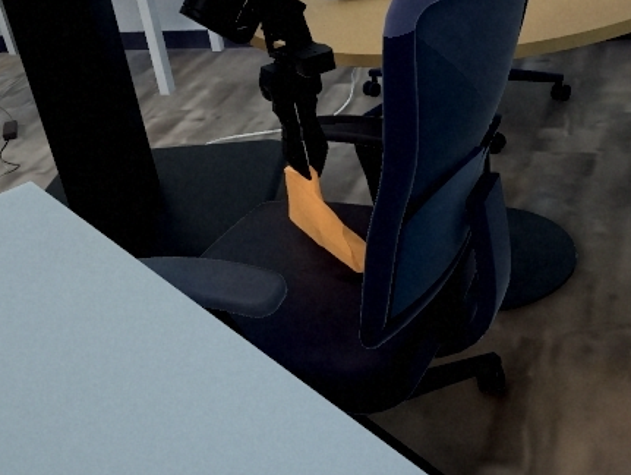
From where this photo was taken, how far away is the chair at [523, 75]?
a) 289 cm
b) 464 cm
a) 289 cm

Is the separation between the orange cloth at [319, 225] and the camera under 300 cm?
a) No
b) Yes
b) Yes

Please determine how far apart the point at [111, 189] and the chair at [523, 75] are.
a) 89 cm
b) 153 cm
b) 153 cm

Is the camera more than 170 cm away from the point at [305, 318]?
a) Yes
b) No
b) No

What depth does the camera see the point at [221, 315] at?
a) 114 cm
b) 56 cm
a) 114 cm

